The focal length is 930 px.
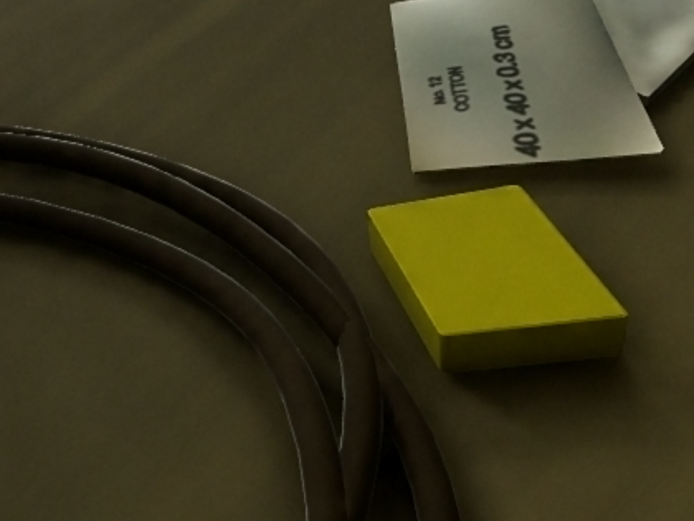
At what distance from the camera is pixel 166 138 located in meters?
0.186

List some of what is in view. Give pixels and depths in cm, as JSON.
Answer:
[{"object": "white paper labels", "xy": [465, 53], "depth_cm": 18.8}, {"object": "small yellow block", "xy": [532, 301], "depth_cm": 13.3}]

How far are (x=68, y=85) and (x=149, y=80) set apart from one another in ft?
0.061

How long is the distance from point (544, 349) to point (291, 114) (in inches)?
3.08

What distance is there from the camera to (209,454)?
0.131 metres

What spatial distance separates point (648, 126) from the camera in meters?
0.166

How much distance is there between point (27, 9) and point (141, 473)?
0.478 ft

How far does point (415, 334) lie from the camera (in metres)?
0.143

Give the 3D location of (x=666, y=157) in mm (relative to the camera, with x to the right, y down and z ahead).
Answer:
(54, -17, 166)

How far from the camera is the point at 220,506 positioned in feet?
0.408

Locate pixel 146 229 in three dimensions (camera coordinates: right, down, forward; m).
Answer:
(-0.037, -0.005, 0.167)

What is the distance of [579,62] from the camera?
0.596 ft

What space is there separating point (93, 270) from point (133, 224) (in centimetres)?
1.3

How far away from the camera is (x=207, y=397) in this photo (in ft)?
0.453

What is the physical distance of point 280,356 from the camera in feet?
0.426
